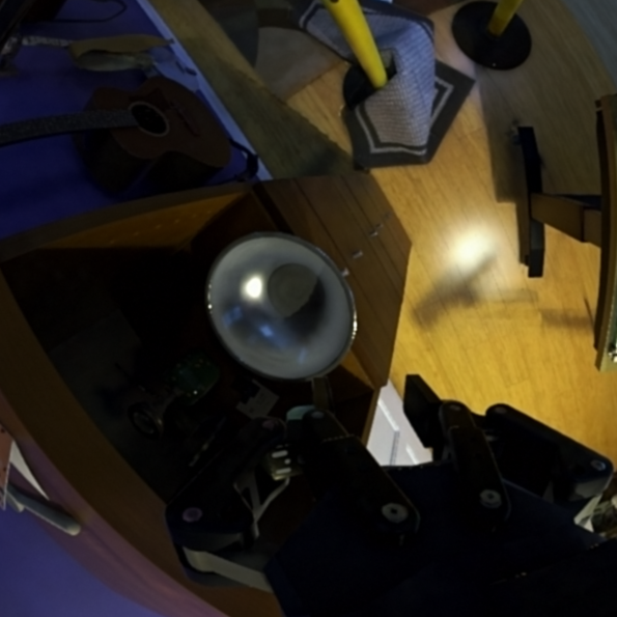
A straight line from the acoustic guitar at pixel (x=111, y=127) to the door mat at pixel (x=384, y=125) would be 102 cm long.
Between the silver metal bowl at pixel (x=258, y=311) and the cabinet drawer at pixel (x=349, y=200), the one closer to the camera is the silver metal bowl.
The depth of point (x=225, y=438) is 60 cm.
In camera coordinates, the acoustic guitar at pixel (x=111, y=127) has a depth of 57 cm.
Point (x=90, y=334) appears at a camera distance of 53 cm.
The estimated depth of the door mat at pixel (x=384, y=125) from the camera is 122 cm.
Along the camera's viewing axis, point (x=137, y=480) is 15 cm out.
